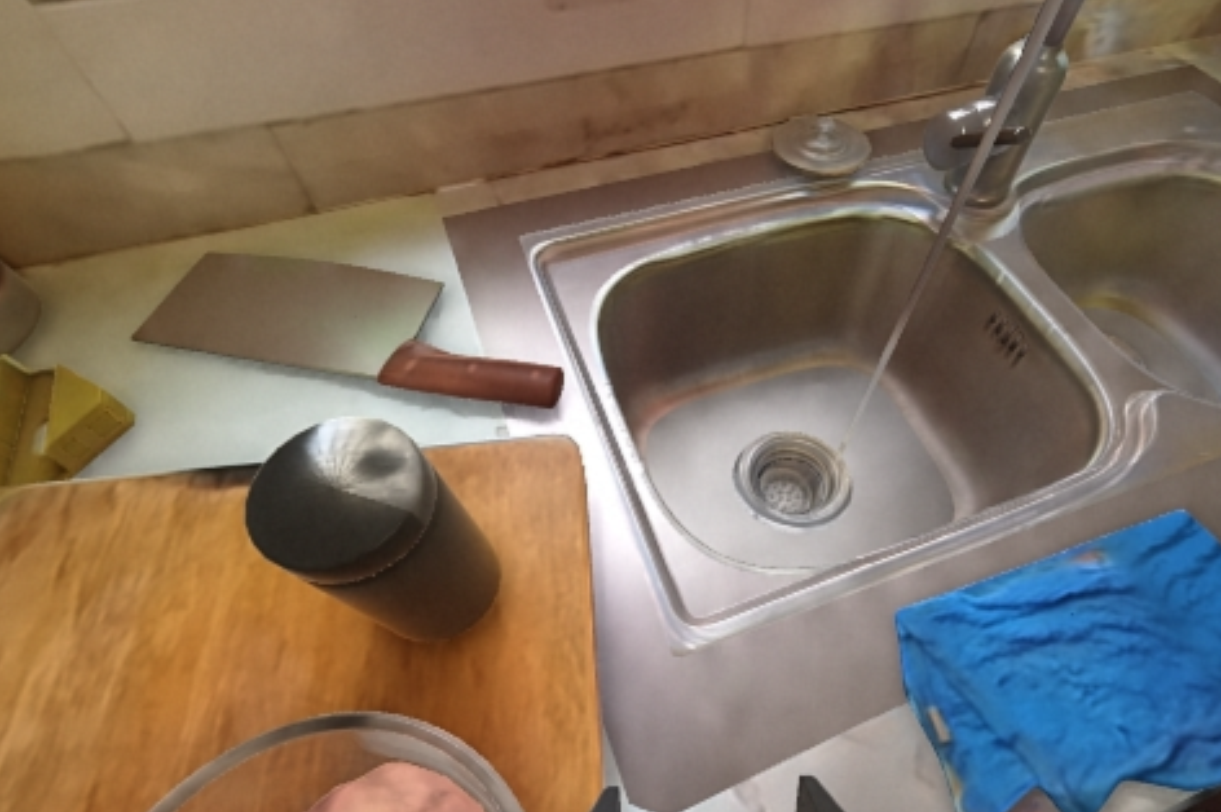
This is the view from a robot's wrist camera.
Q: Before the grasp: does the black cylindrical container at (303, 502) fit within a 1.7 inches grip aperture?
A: No
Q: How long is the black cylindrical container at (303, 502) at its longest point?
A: 4.3 inches
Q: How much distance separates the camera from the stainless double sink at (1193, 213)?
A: 23.1 inches
